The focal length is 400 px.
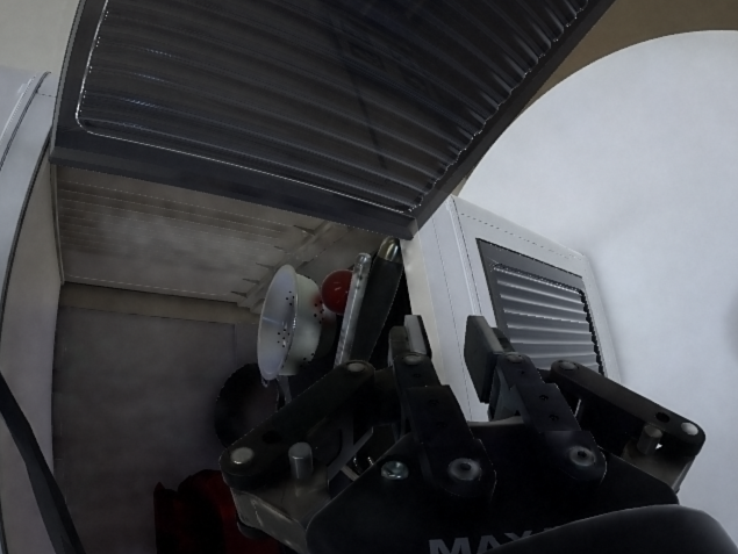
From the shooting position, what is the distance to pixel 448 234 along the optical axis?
25.9 cm

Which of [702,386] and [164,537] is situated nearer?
[164,537]

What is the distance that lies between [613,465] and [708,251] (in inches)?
15.92

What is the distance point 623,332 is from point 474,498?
0.435 m

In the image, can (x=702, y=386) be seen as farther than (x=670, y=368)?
No

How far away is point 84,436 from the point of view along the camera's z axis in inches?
11.25

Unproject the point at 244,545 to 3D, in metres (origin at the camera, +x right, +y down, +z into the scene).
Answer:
(-0.072, 0.152, 0.181)

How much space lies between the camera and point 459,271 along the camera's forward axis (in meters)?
0.252

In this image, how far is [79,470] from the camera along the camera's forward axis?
26.9 cm

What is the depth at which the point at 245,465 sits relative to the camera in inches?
2.98

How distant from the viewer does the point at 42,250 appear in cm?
20.7

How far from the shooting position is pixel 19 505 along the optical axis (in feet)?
0.402

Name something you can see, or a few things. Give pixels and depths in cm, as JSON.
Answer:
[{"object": "small colander", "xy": [298, 329], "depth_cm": 29.8}]

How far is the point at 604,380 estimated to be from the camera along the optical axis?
10.7cm

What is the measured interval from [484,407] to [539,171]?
413mm

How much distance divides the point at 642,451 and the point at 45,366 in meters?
0.389

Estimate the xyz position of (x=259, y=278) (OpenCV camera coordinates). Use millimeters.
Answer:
(-109, 1, 385)

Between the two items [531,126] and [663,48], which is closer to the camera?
[663,48]
